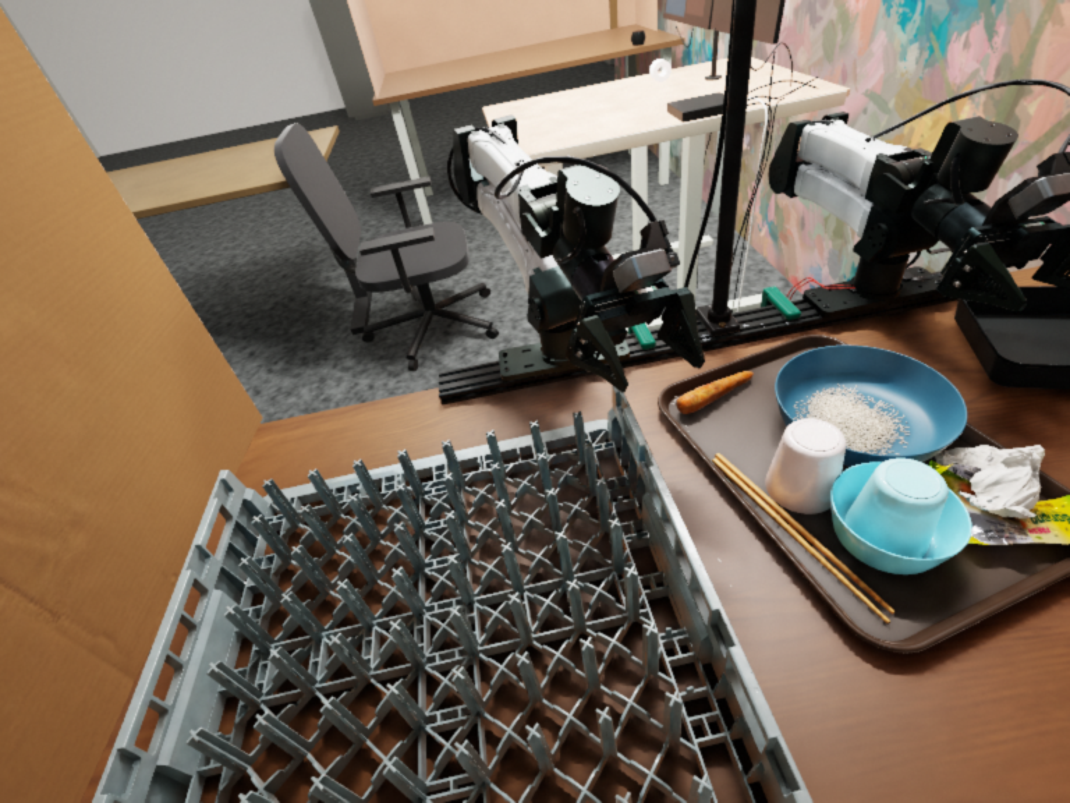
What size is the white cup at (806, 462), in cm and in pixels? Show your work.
True span ≈ 10.7 cm
Endpoints: (791, 511), (821, 419)
Apparent span = √((821 − 791)² + (511 − 419)²) = 97 px
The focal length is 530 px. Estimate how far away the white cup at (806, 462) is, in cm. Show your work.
Distance = focal length × true span ÷ apparent span = 530 × 10.7 ÷ 97 = 58.5 cm
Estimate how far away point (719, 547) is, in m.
0.578
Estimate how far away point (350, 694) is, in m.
0.498
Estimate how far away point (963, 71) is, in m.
1.286
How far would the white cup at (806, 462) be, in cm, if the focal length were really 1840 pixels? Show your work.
Distance = focal length × true span ÷ apparent span = 1840 × 10.7 ÷ 97 = 203.0 cm
